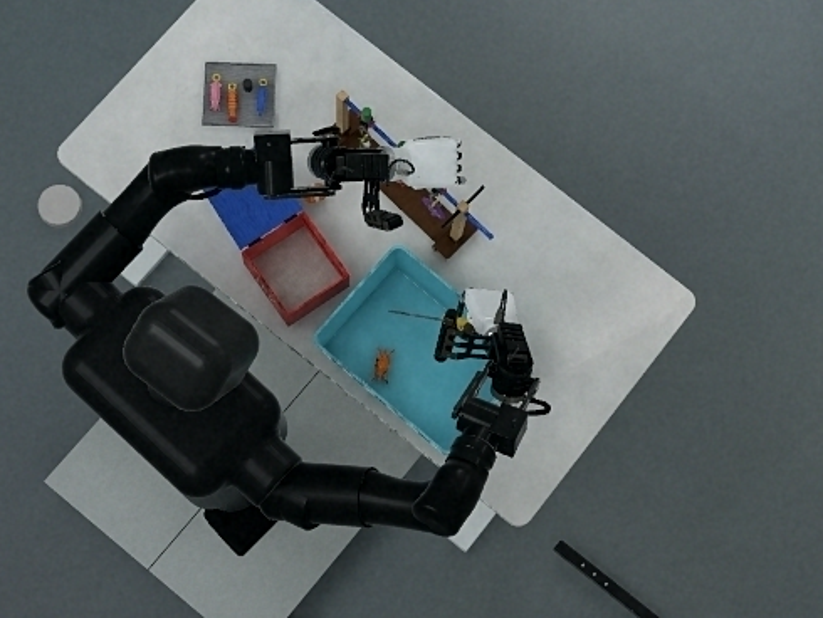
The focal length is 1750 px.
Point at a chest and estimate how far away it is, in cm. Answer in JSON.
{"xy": [299, 259], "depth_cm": 310.7}
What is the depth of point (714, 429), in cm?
384.6
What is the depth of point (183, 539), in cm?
356.5
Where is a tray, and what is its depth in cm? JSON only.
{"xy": [241, 79], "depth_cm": 318.9}
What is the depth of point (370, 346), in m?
3.078
